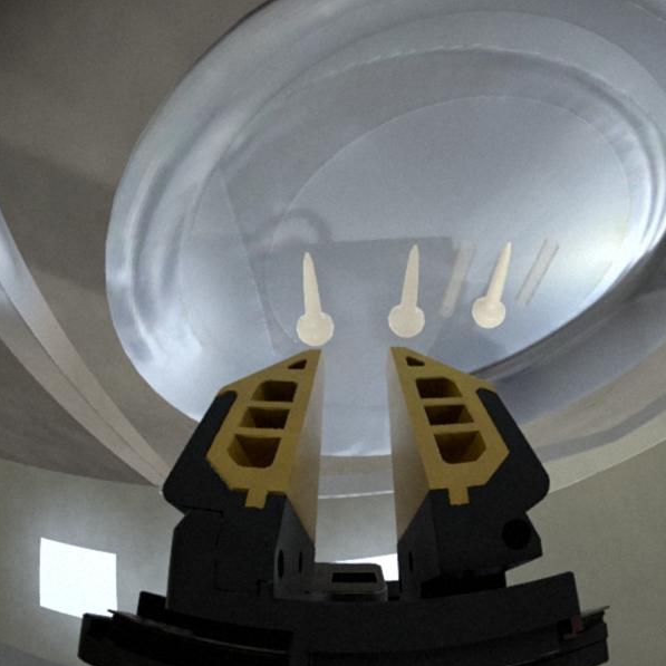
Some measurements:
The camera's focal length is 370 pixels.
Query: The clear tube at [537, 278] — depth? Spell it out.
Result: one hundred forty-four millimetres
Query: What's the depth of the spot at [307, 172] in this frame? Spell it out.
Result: one hundred millimetres
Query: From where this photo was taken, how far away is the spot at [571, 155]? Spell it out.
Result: ninety-eight millimetres
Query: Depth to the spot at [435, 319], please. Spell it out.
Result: one hundred seventy-five millimetres
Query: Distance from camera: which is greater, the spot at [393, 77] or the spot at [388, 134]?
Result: the spot at [388, 134]
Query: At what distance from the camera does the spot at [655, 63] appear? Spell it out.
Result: fifty-one millimetres
